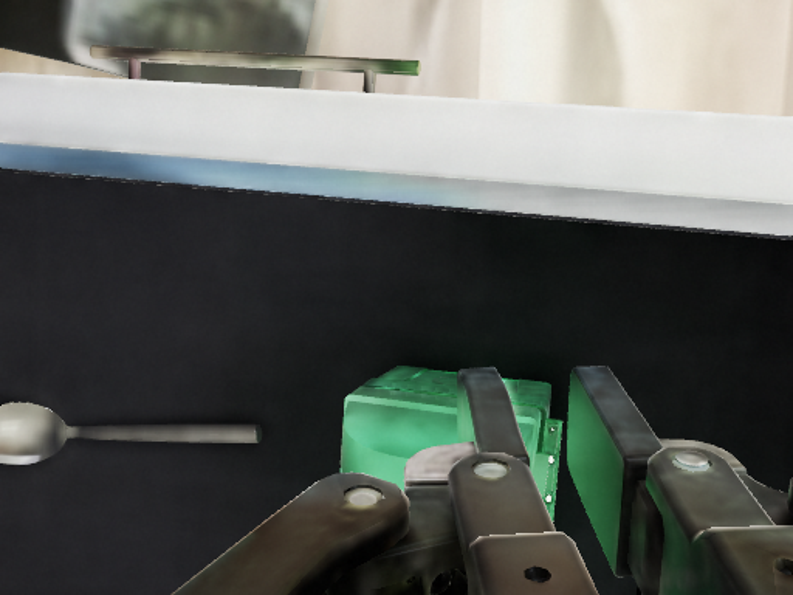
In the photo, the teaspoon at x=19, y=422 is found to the left of the gripper.
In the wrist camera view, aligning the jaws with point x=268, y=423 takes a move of 8.5 cm left and 12.4 cm down.
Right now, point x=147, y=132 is 10.7 cm from the gripper tips.
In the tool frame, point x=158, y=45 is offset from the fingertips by 14.0 cm left, 5.7 cm up and 31.1 cm forward.
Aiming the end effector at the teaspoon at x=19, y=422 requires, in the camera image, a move down.
